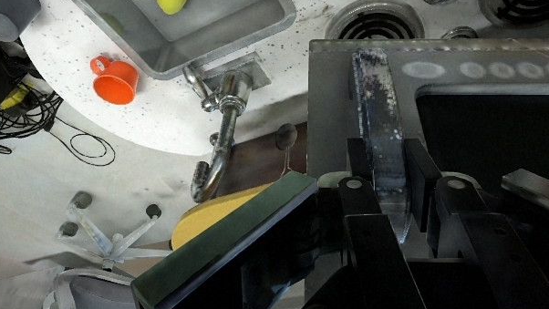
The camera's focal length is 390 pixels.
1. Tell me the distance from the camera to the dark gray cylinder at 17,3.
0.480m
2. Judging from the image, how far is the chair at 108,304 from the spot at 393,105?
1.995m
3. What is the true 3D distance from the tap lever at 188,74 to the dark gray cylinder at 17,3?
0.216m
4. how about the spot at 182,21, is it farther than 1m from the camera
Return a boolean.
false
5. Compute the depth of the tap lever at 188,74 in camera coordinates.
0.549m
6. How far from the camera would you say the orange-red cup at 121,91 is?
0.602m
